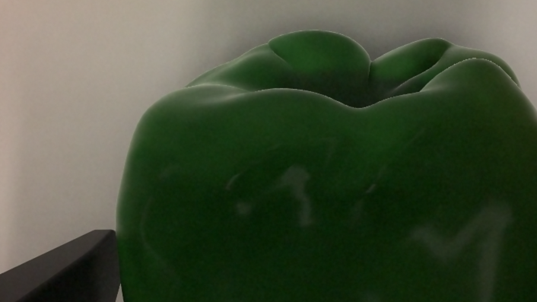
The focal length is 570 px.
TCP to the point at column 14, row 31, side/vertical/depth components (inches)?
=> 3.5 inches to the left, 1.3 inches up, 2.7 inches forward.
TCP to the point at column 93, row 4, side/vertical/depth components (inches)?
=> 2.5 inches to the left, 1.6 inches up, 2.5 inches forward.
Would you say the point at column 39, row 230 is left or right of the gripper?
=> Left.
What is the projected distance from the fingertips to the point at column 39, row 230 along the approach direction (inches)?
=> 2.2 inches.
